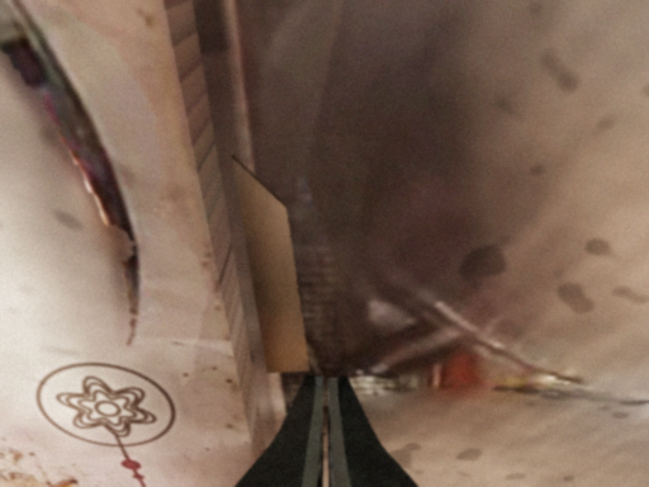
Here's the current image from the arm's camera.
**Question:** Roughly how far is the flat tan strip at (275, 265) from the point at (186, 1) in the actual scene?
**Answer:** Looks like 5.3 cm.

**Question:** What distance is the flat tan strip at (275, 265) from the camera at?
**Answer:** Looks like 9.4 cm.

**Question:** Q: distance between the point at (292, 341) and the point at (39, 225)?
**Answer:** About 6.2 cm, straight-line.

